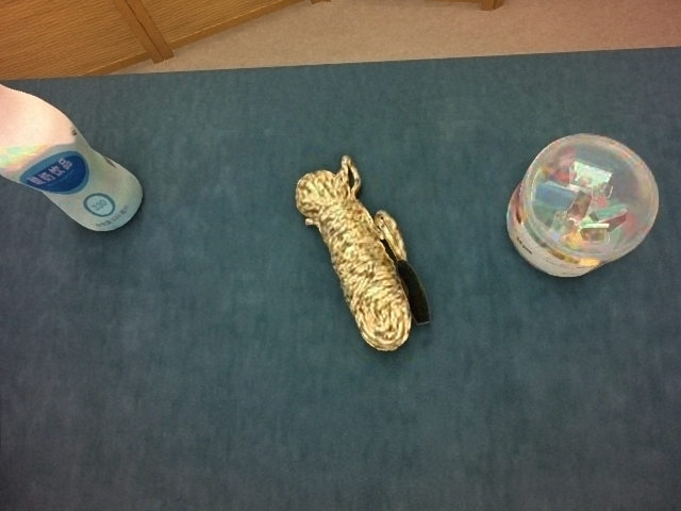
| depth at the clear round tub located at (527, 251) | 0.406 m |
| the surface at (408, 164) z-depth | 0.454 m |
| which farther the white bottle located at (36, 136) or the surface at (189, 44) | The surface at (189, 44) |
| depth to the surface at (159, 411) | 0.409 m |
